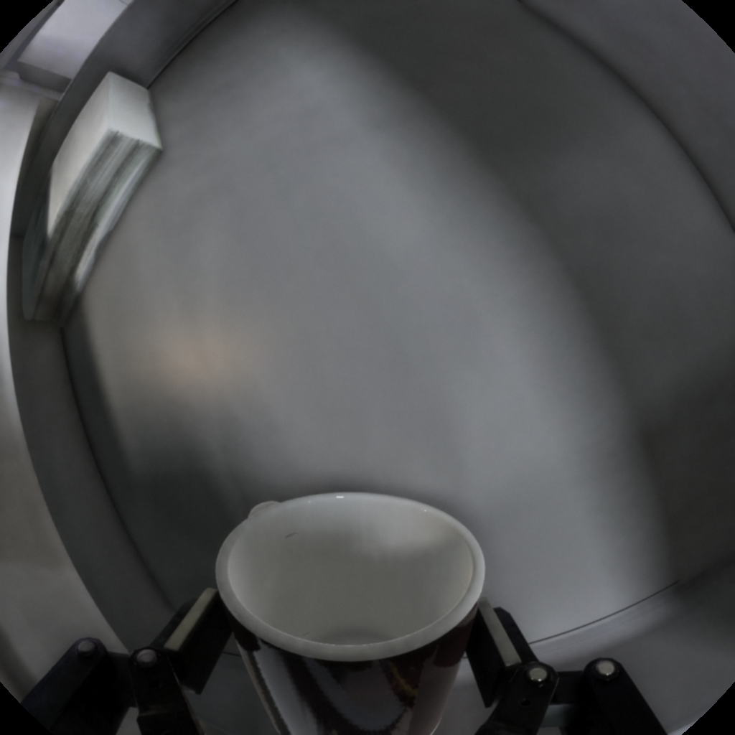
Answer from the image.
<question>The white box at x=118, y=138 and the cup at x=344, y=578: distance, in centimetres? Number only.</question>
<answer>29</answer>
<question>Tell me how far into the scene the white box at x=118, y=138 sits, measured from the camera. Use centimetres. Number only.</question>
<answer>13</answer>
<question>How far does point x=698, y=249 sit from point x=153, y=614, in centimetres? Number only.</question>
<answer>44</answer>
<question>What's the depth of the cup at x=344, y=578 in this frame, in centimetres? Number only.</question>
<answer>13</answer>
